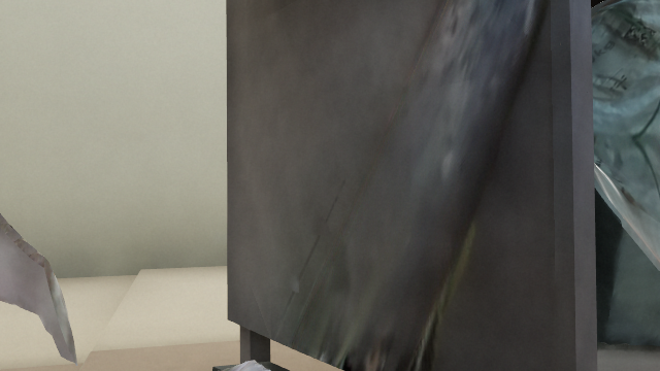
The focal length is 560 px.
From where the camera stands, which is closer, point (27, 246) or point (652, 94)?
point (27, 246)

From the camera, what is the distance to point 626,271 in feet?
1.77

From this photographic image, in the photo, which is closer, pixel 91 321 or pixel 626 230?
pixel 626 230

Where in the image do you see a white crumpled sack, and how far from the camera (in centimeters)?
(21, 272), 34.1 centimeters

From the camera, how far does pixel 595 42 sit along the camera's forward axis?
2.011 feet

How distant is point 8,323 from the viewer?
168.0cm

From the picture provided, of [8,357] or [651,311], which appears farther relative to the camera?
[8,357]

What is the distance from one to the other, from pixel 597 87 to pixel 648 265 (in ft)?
0.63

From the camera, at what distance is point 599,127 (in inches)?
23.11

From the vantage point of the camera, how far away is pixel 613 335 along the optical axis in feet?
1.93

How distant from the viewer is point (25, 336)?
4.988 feet

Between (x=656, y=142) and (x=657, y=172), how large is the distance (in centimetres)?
3.1

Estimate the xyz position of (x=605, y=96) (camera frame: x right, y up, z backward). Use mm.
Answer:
(289, 94, -590)

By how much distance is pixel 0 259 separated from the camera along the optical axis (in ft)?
1.12

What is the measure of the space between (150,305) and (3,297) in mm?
1515

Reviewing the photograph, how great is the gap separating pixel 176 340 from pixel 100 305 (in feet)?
2.29

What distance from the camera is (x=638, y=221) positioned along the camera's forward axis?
561 mm

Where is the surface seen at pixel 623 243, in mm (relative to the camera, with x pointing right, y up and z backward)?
(272, -54, -521)
